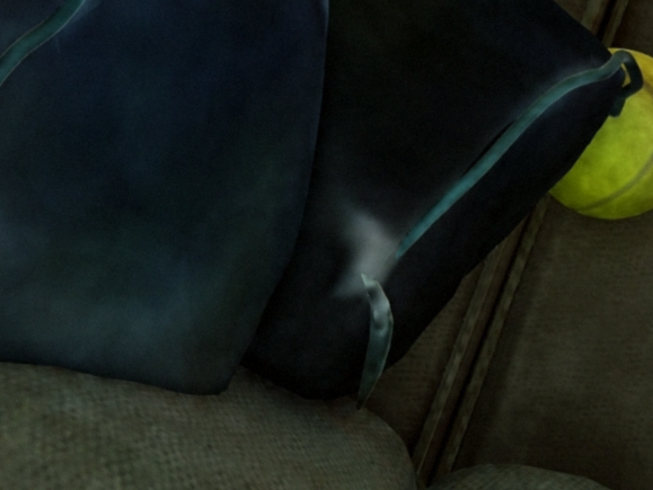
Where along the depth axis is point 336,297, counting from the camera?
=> 22.1 inches.
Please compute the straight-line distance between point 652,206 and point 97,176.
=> About 11.0 inches.
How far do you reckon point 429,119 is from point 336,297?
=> That's roughly 2.4 inches.
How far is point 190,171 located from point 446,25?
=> They're about 4.7 inches apart.
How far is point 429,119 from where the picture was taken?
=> Its depth is about 22.1 inches.
